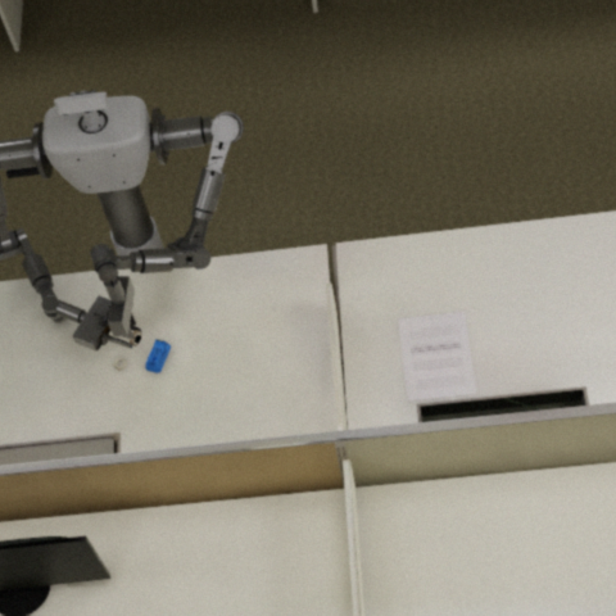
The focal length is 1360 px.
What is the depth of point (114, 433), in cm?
422.9
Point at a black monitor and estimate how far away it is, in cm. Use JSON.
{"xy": [8, 573], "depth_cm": 386.2}
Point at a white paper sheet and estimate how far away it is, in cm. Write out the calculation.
Location: (427, 374)
Edge pixels: (403, 360), (470, 352)
Size in the image = sqrt((470 - 403)**2 + (360 - 352)**2) = 67 px
Real size ~ 21.0 cm
Distance = focal length * real size / size in the image = 1360 * 21.0 / 67 = 426.3 cm
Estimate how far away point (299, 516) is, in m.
3.994
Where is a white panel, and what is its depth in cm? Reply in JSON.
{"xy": [338, 399], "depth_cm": 395.1}
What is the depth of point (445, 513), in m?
3.933
